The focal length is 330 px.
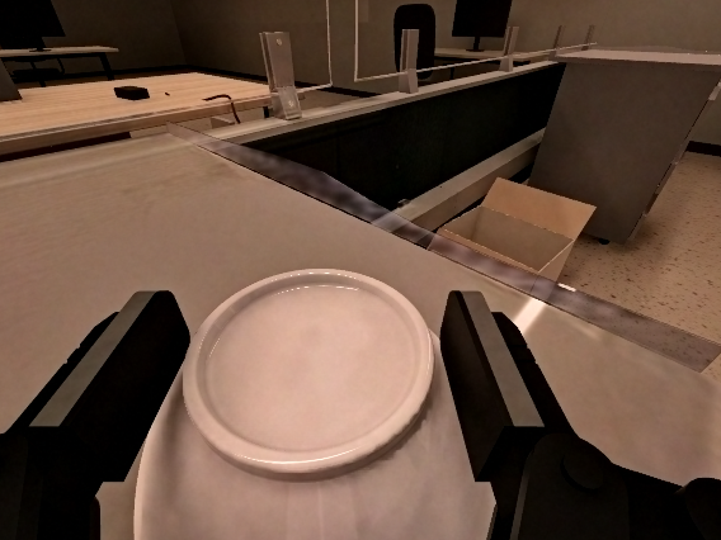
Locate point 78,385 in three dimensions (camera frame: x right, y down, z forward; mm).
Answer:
(-52, 21, 60)

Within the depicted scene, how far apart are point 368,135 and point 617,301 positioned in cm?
134.4

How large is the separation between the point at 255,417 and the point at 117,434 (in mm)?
26

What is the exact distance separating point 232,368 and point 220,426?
18mm

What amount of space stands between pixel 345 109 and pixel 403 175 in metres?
0.413

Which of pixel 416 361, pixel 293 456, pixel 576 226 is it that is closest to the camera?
pixel 293 456

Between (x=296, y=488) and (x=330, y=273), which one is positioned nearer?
(x=296, y=488)

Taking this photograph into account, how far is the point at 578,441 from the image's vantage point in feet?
0.173

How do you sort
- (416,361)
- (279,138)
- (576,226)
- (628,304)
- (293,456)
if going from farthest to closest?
(628,304) > (576,226) > (279,138) > (416,361) > (293,456)

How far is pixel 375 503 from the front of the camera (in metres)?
0.068

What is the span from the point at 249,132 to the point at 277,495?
0.717m

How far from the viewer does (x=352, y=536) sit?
0.067 meters

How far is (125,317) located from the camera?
0.241 feet

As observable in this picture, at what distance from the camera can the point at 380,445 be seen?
0.220 feet

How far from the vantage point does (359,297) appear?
10.8cm

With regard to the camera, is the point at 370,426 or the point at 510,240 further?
the point at 510,240

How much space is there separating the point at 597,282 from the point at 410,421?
1.903 meters

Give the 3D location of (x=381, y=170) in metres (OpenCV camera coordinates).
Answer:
(0.067, -0.329, 1.097)

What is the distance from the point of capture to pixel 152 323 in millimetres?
77

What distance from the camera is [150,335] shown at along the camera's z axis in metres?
0.076

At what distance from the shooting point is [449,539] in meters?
0.077

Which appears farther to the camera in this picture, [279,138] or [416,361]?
[279,138]

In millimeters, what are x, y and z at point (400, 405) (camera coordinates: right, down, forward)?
(9, 30, 75)
